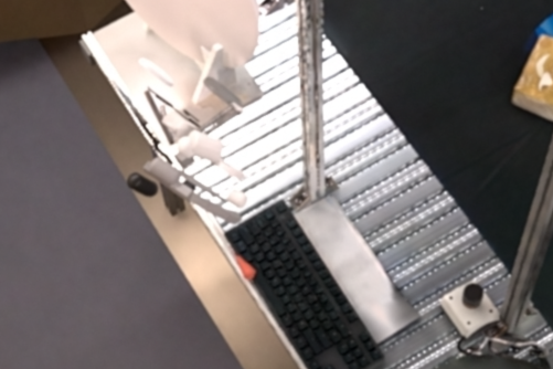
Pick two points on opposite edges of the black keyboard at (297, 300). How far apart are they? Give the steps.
Actual size ≈ 12.8 cm
Edge pixels: (273, 316), (334, 278)
Apparent size = sqrt((334 - 273)^2 + (316 - 278)^2) = 72 px
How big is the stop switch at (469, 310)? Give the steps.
Actual size ≈ 9.0 cm
Edge pixels: (455, 289), (484, 331)
Apparent size = sqrt((484 - 455)^2 + (331 - 289)^2) = 51 px
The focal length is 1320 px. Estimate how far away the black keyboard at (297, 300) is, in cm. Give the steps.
Depth = focal length * actual size / apparent size = 1320 * 12.8 / 72 = 234.7 cm
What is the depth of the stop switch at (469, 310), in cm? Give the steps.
Depth = focal length * actual size / apparent size = 1320 * 9.0 / 51 = 232.9 cm
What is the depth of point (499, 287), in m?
2.37
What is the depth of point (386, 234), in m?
2.42
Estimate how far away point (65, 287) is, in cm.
322.5
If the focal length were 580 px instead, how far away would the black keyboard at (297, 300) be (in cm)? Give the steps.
Depth = focal length * actual size / apparent size = 580 * 12.8 / 72 = 103.1 cm
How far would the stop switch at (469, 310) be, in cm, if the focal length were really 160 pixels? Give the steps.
Depth = focal length * actual size / apparent size = 160 * 9.0 / 51 = 28.2 cm
